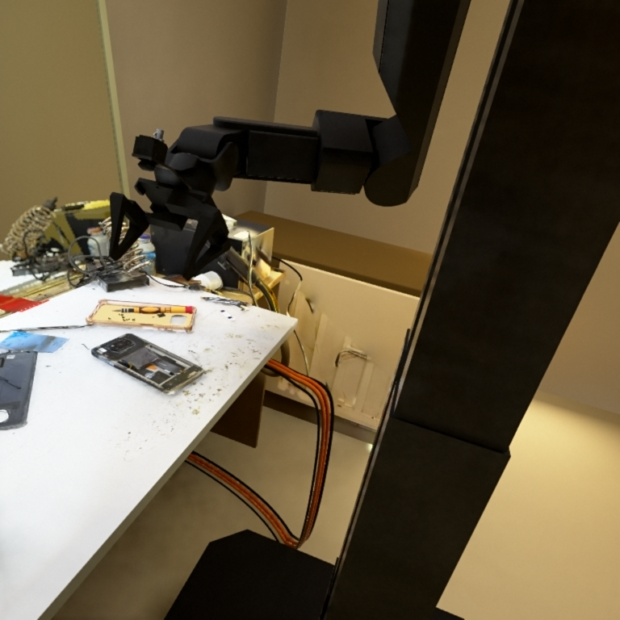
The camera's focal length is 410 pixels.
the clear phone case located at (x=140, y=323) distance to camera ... 0.710 m.
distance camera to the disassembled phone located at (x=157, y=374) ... 0.606 m.
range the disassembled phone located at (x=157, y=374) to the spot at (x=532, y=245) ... 0.540 m.
